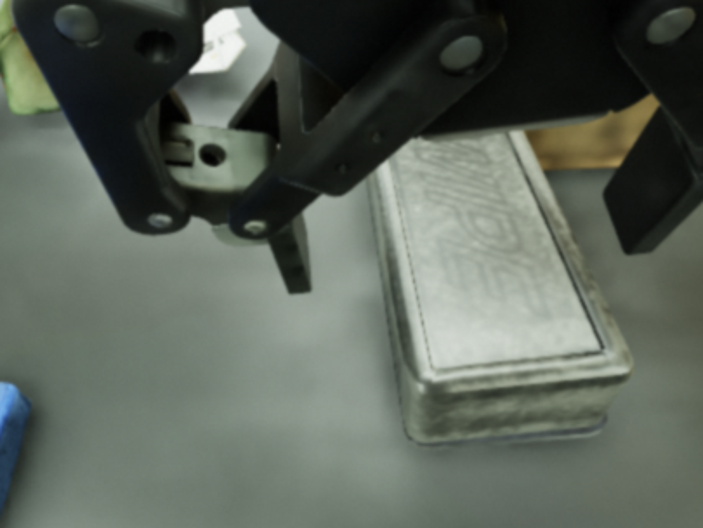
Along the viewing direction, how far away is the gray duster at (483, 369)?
13.1 cm
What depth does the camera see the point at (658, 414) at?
15.3 cm
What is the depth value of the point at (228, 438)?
15.6 cm
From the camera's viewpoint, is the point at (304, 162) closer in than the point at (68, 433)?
yes
